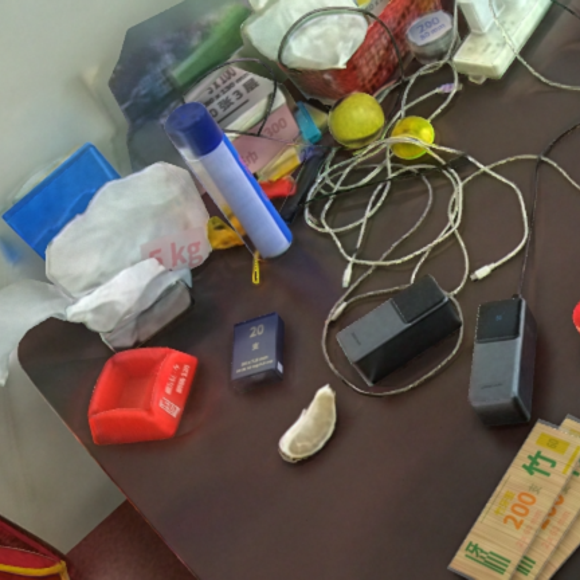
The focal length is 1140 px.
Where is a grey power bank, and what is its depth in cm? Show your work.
Position in the image: (517, 328)
Endpoints: (498, 425), (507, 299)
Span in the image = √((507 - 498)² + (425 - 299)²) = 126 px
Real span ≈ 13.4 cm
Distance = focal length · real span / span in the image = 1140 · 13.4 / 126 = 121.2 cm
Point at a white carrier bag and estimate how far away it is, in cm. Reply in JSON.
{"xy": [44, 300], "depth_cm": 140.7}
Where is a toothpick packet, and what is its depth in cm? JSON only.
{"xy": [543, 462], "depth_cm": 111.2}
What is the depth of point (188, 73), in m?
1.474
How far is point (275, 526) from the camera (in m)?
1.205
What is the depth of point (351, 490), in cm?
119.7
